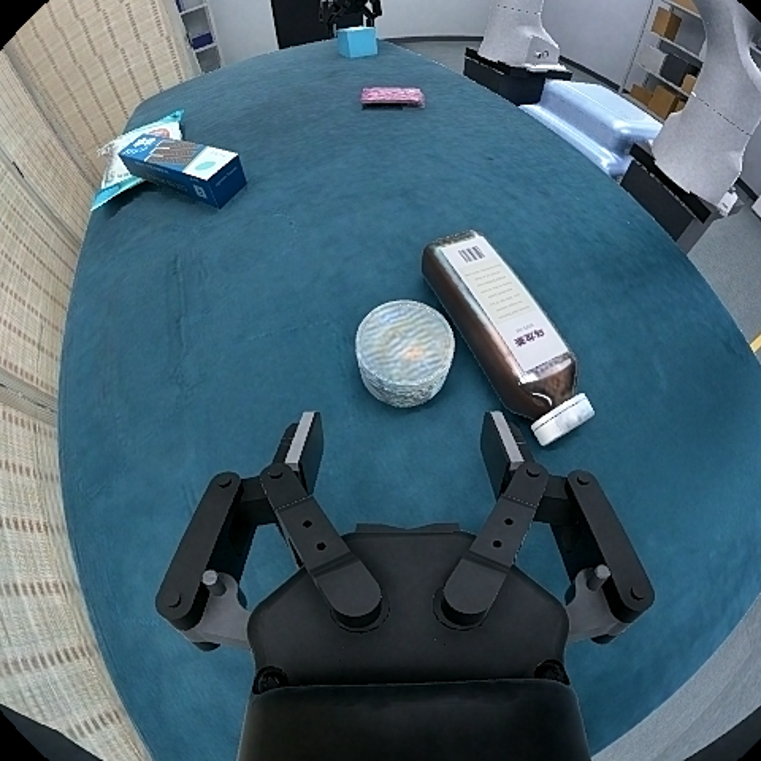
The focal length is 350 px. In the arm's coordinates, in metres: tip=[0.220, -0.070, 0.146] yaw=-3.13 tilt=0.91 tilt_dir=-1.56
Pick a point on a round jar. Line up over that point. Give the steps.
Round jar: pixel (392, 398)
Where the gripper would land: (400, 454)
Offset right in the image ≈ -0.005 m
Offset up in the image ≈ 0.032 m
Image right, in the arm's axes = (cos(yaw), sin(yaw)) = (cos(-3.13), sin(-3.13)) = (-1.000, -0.012)
Image up, in the arm's axes = (-sin(yaw), cos(yaw)) = (0.012, -1.000)
Move = offset right × image right + offset up × image up = -0.005 × (-1.000, -0.012) + 0.032 × (0.012, -1.000) = (0.005, -0.032) m
Target = tip + move = (0.220, -0.070) + (0.005, -0.032) = (0.225, -0.102) m
Distance to move = √(0.005² + (-0.032)²) = 0.032 m
Already lined up (within 0.02 m)? 0.032 ≥ 0.02, so no
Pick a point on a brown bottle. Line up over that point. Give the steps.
Brown bottle: pixel (473, 271)
Where the gripper would land: (400, 454)
Offset right in the image ≈ 0.050 m
Offset up in the image ≈ 0.114 m
Image right, in the arm's axes = (cos(yaw), sin(yaw)) = (cos(-3.13), sin(-3.13)) = (-1.000, -0.012)
Image up, in the arm's axes = (-sin(yaw), cos(yaw)) = (0.012, -1.000)
Move = offset right × image right + offset up × image up = 0.050 × (-1.000, -0.012) + 0.114 × (0.012, -1.000) = (-0.049, -0.115) m
Target = tip + move = (0.220, -0.070) + (-0.049, -0.115) = (0.171, -0.185) m
Distance to move = √((-0.049)² + (-0.115)²) = 0.125 m
Already lined up (within 0.02 m)? 0.125 ≥ 0.02, so no
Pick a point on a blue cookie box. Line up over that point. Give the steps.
Blue cookie box: pixel (211, 165)
Where the gripper would land: (400, 454)
Offset right in the image ≈ -0.195 m
Offset up in the image ≈ 0.277 m
Image right, in the arm's axes = (cos(yaw), sin(yaw)) = (cos(-3.13), sin(-3.13)) = (-1.000, -0.012)
Image up, in the arm's axes = (-sin(yaw), cos(yaw)) = (0.012, -1.000)
Move = offset right × image right + offset up × image up = -0.195 × (-1.000, -0.012) + 0.277 × (0.012, -1.000) = (0.198, -0.275) m
Target = tip + move = (0.220, -0.070) + (0.198, -0.275) = (0.418, -0.345) m
Distance to move = √(0.198² + (-0.275)²) = 0.339 m
Already lined up (within 0.02 m)? 0.339 ≥ 0.02, so no
